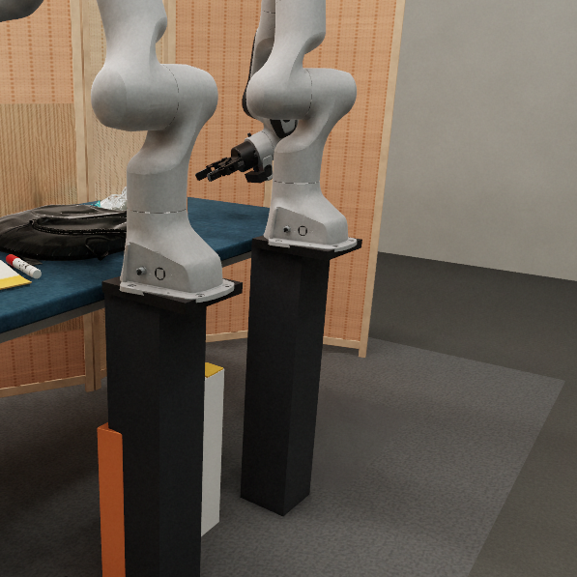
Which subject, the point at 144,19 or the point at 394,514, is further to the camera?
the point at 394,514

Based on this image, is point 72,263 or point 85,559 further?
point 85,559

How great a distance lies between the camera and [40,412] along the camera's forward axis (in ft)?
7.497

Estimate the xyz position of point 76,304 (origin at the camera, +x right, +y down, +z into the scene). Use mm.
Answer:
(-399, 30, 1256)

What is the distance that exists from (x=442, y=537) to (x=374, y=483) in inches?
10.73

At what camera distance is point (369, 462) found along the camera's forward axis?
7.074 ft

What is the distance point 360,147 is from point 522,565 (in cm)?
162.1

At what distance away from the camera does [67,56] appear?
2.140 meters

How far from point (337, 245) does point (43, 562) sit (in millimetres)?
1026

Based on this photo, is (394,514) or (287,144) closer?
(287,144)

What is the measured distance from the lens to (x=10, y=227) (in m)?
1.546

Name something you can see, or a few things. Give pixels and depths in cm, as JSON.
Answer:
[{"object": "black backpack", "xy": [97, 225], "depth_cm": 156.8}]

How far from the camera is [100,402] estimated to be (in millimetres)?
2395

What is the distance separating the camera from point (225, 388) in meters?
2.597

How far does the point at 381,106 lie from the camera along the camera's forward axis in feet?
8.954

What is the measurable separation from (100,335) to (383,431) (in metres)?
1.051

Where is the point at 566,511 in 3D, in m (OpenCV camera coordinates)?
(0.742, 0.612, 1.996)

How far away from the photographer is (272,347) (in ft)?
5.694
